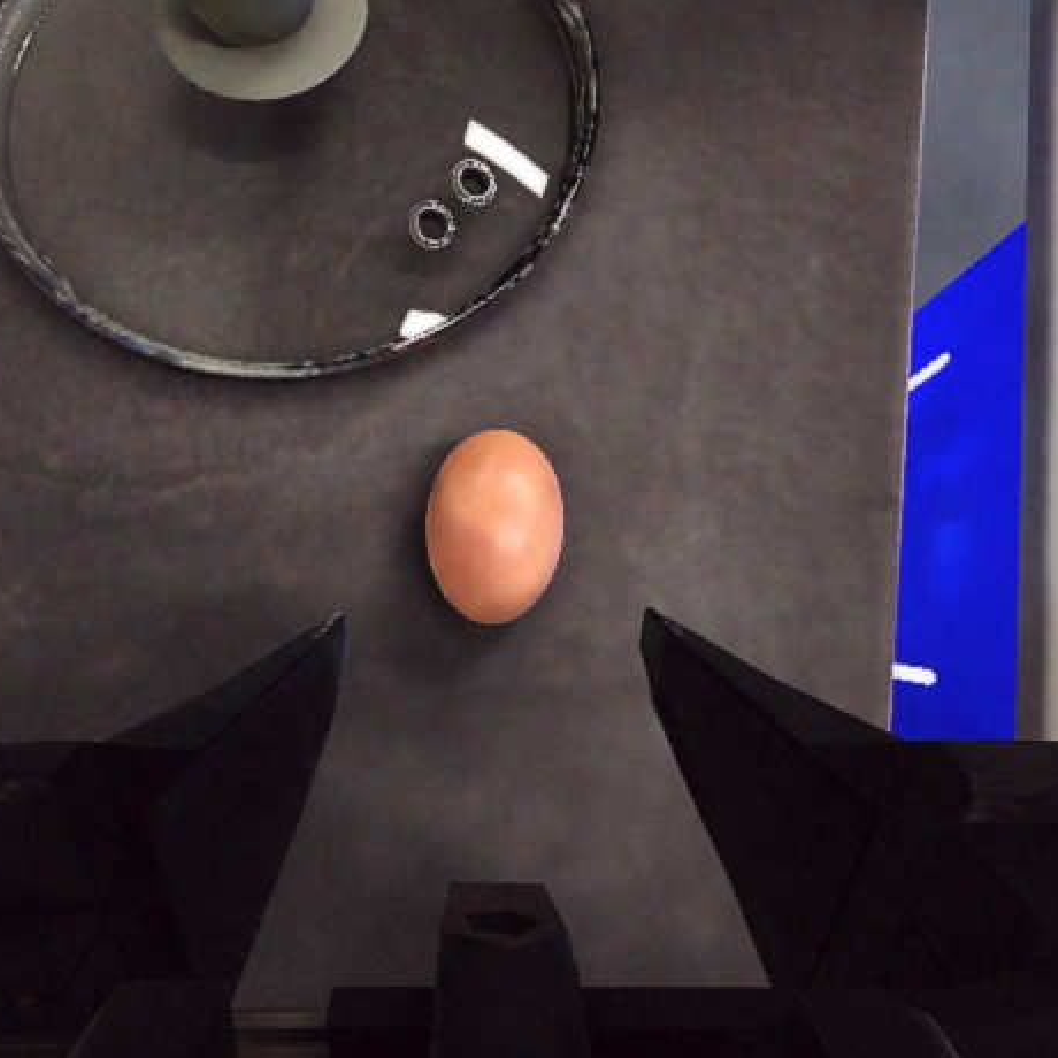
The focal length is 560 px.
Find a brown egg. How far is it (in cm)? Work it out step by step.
Position in the image: (479, 534)
Opposite edges: (494, 430), (494, 623)
Size in the image = 623 - 430 = 193 px
Physical size ≈ 5.7 cm
Depth = focal length · physical size / size in the image = 560 · 5.7 / 193 = 16.5 cm
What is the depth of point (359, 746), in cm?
18.2
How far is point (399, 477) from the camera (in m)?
0.198
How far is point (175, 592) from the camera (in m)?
0.190
